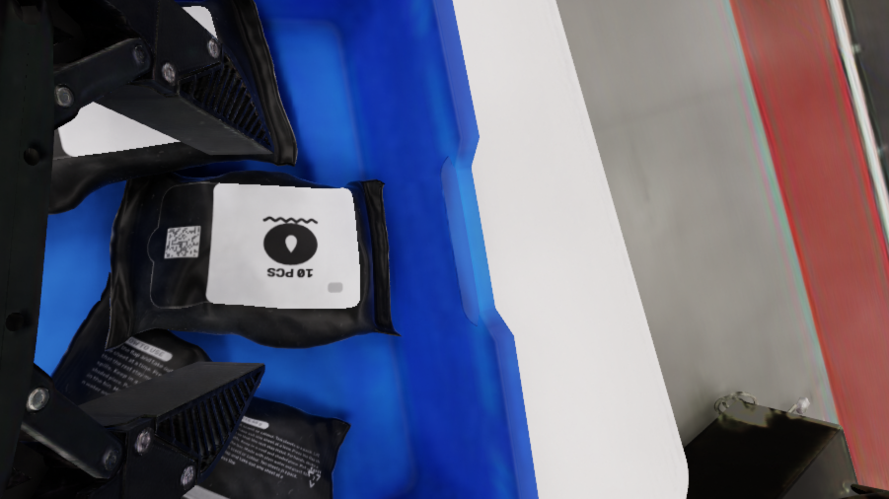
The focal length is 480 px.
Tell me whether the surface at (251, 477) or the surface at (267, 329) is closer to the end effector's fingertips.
The surface at (267, 329).
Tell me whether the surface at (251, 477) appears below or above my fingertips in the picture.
Below.
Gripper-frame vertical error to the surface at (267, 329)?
0.032 meters down.
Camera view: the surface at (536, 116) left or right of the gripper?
Right.
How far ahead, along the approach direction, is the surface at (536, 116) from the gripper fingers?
0.147 meters.
